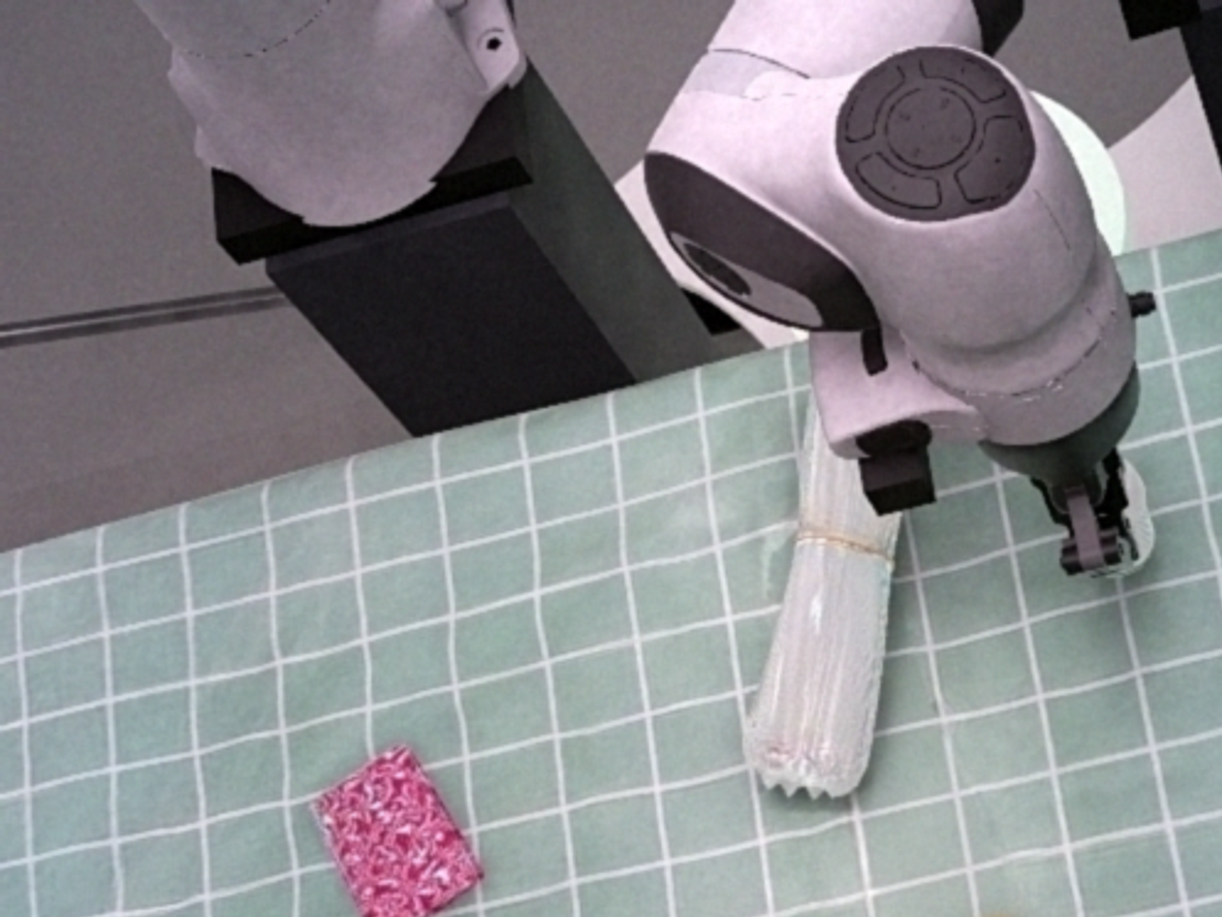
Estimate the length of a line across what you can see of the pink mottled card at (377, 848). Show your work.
Physical size: about 5.6 cm
Endpoints: (342, 868), (442, 813)
Size in the image = sqrt((442 - 342)^2 + (868 - 813)^2) = 114 px
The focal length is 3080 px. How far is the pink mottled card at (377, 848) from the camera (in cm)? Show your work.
Depth = focal length * physical size / size in the image = 3080 * 5.6 / 114 = 151.3 cm
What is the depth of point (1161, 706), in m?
1.409
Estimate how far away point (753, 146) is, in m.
1.138
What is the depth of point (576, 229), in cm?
175.4
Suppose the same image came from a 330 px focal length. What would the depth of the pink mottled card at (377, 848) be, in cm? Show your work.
Depth = focal length * physical size / size in the image = 330 * 5.6 / 114 = 16.2 cm
